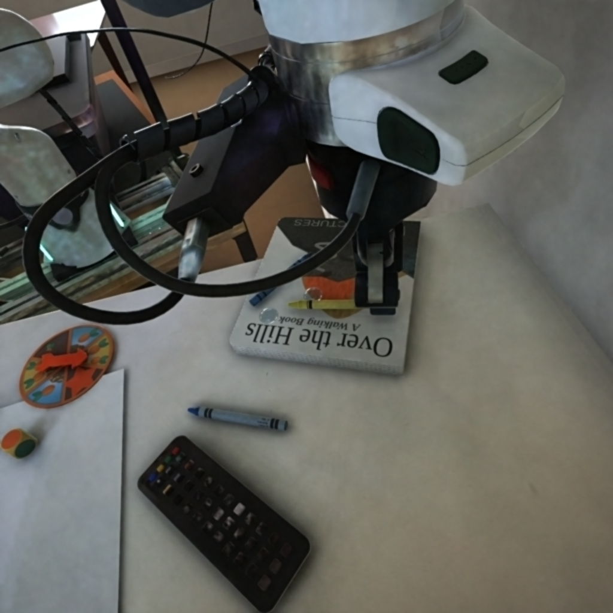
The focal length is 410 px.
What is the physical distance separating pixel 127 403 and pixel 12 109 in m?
0.917

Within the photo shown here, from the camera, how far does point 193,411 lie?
1.165ft

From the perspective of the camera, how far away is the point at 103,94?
1.464 m

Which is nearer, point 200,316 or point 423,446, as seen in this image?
point 423,446

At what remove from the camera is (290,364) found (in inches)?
14.78

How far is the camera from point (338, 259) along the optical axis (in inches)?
16.77

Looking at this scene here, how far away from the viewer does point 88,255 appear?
0.800 meters

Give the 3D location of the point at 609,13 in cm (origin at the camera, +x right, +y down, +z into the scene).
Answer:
(18.6, -18.0, 25.2)

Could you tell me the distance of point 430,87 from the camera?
160 millimetres

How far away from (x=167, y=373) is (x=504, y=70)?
0.349 metres

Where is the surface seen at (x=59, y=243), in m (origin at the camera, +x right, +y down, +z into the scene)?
(-0.465, -0.119, 0.774)

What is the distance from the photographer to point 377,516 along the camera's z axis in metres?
0.288

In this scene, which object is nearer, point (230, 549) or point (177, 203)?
point (177, 203)

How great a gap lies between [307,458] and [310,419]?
1.27 inches

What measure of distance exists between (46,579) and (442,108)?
0.388m

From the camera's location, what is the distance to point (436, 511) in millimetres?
284

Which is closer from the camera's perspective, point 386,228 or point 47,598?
point 386,228

